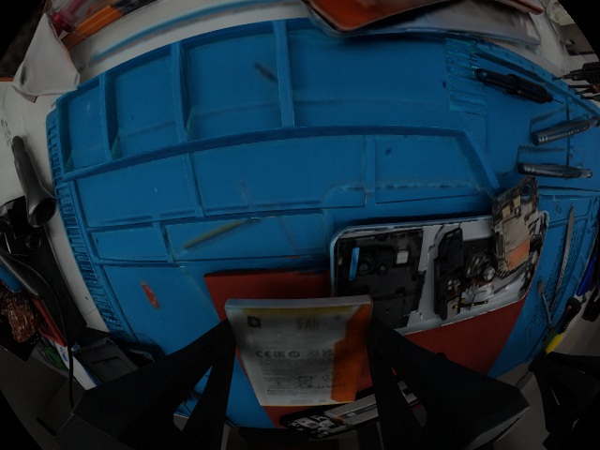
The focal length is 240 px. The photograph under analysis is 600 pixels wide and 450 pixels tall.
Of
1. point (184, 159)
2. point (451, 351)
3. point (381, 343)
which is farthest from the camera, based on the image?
point (451, 351)

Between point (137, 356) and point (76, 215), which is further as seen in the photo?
point (137, 356)

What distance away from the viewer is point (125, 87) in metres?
0.09

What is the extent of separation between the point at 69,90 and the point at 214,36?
97mm

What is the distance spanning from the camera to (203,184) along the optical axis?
11.0 centimetres

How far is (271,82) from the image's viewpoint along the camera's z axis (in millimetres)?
94

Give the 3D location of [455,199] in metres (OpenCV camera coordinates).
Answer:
(0.086, -0.014, 0.110)

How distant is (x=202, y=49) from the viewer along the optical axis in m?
0.09

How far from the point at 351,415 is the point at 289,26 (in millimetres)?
290

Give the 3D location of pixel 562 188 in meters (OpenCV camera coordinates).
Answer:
(0.205, -0.028, 0.100)

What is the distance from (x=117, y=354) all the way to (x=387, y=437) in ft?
0.71

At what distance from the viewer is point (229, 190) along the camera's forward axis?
0.11 meters

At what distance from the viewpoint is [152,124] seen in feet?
0.32

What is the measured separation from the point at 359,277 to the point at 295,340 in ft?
0.14

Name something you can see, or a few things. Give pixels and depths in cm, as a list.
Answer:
- phone circuit board (506,219): 9.8 cm
- dark flared tube (46,206): 10.8 cm
- black loudspeaker module (451,290): 11.7 cm
- white tissue (73,86): 7.4 cm

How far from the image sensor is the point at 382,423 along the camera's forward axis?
67mm

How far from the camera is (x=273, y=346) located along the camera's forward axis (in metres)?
0.10

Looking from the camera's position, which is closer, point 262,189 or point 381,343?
point 381,343
